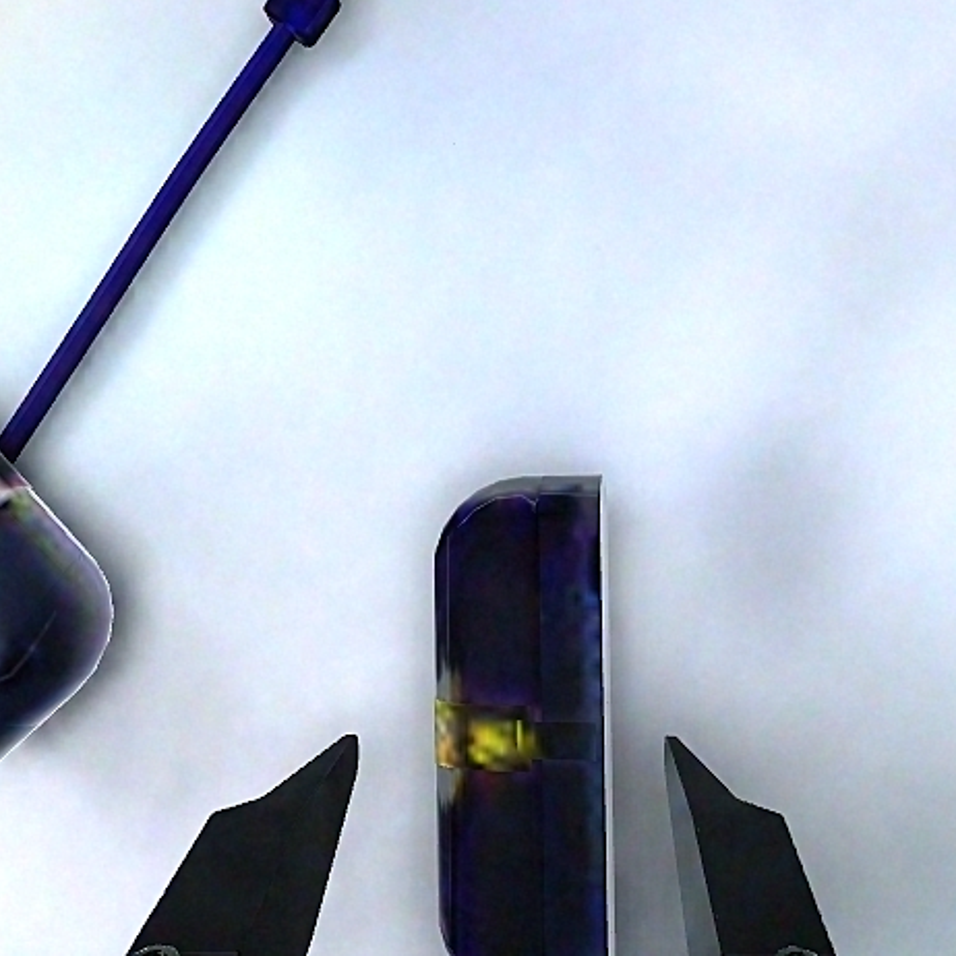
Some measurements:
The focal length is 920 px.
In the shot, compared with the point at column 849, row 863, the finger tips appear higher.
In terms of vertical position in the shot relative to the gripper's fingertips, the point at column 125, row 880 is further down.
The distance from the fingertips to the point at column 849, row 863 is 8 cm.
